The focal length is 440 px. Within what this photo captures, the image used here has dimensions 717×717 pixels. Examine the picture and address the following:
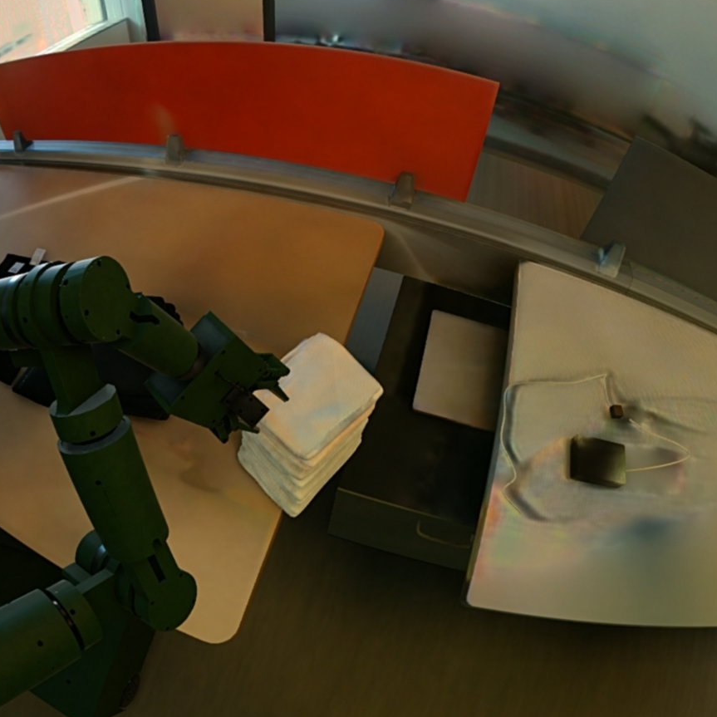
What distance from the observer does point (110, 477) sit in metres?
0.28

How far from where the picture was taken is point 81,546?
0.38 m

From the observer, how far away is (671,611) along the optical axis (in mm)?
570

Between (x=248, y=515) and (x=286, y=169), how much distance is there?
2.644 ft

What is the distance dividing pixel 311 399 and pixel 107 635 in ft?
2.81

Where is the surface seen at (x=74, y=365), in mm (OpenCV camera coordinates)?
(-198, 5, 263)

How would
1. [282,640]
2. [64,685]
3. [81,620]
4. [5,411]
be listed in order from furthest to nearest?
[282,640], [64,685], [5,411], [81,620]

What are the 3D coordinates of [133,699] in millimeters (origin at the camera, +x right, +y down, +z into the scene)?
(-683, 1063, 945)

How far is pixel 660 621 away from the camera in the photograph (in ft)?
1.84

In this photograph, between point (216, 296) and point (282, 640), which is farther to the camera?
point (282, 640)

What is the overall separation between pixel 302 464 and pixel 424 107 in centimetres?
72.2

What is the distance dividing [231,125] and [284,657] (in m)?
1.48

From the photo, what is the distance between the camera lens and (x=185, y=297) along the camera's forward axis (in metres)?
0.85

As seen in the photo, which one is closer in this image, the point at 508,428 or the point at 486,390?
the point at 508,428

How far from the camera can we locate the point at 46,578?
0.77 meters

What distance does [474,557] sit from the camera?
0.62 meters

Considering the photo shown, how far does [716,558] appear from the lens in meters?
0.62
